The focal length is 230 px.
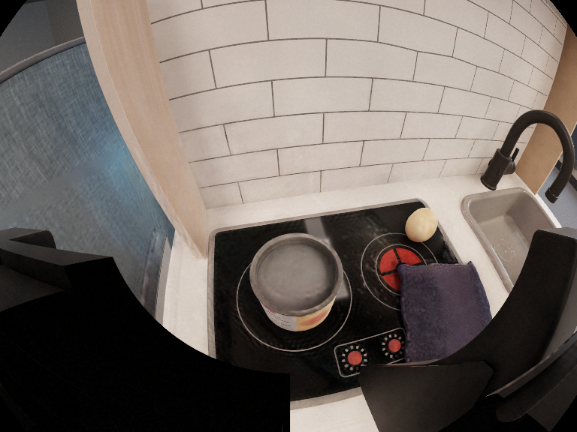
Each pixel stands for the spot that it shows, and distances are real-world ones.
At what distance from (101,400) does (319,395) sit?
177 millimetres

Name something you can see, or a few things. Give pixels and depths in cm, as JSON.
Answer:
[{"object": "egg-shaped toy", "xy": [427, 226], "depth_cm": 20.7}]

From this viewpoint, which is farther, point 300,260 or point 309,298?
point 300,260

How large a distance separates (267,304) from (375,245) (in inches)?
5.45

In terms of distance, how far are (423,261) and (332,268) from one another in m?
0.118

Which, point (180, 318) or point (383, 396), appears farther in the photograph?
point (180, 318)

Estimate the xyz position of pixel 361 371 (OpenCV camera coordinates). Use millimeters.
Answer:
(39, 84, 103)

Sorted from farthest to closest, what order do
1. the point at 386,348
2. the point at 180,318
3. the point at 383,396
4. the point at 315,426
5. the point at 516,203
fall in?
the point at 516,203 > the point at 180,318 > the point at 386,348 > the point at 315,426 > the point at 383,396

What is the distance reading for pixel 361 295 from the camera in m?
0.196

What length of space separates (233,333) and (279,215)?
14.0 centimetres

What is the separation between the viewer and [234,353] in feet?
0.547

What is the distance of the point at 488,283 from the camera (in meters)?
0.189

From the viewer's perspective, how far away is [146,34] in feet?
0.373

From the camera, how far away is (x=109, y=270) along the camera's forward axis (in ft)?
0.043

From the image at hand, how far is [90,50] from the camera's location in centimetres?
7.3

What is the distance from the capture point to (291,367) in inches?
6.25

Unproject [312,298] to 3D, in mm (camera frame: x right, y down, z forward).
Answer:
(17, 57, 154)

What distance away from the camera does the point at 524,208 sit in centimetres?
28.7
